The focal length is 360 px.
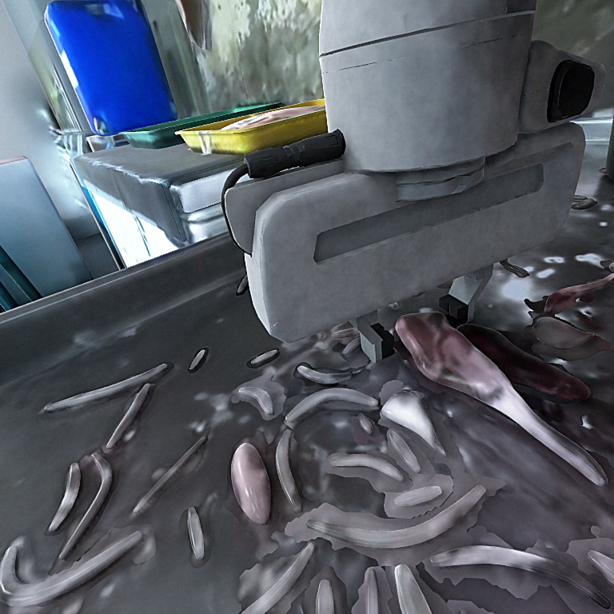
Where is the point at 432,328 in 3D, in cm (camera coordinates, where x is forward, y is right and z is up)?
(22.9, 8.0, -1.4)

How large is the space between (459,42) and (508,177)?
0.093m

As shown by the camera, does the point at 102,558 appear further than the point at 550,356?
No

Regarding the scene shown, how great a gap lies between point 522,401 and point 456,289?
3.74 inches

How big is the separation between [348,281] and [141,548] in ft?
0.496

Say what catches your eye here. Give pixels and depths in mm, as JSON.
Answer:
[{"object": "long pink trimming", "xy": [444, 357], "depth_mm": 210}, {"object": "scrap shred", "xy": [125, 427], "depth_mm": 217}]

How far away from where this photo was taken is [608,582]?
0.402 ft

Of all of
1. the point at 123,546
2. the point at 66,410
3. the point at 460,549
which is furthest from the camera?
the point at 66,410

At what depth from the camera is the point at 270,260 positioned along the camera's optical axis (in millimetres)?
160

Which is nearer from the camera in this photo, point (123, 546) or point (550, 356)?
point (123, 546)

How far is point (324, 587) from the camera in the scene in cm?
13.2

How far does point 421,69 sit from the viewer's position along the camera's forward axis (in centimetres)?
13.0

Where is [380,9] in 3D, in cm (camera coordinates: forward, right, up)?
(12.6, 2.6, 10.4)

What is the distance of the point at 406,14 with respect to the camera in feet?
0.404

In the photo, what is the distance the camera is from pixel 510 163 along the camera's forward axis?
0.589 ft

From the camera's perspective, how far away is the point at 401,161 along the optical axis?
0.490 ft

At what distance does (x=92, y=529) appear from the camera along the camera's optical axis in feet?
0.551

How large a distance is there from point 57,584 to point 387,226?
0.209 m
